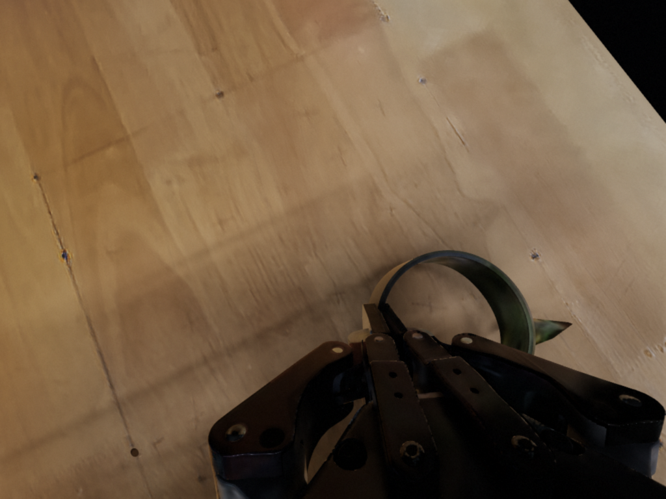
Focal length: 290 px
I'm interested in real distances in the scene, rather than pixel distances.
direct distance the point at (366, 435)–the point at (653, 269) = 25.6 centimetres
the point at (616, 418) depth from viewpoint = 7.8 centimetres
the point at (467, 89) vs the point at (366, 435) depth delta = 15.4 centimetres
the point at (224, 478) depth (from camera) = 7.3 centimetres
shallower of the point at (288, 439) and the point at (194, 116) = the point at (288, 439)
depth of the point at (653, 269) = 20.7 centimetres
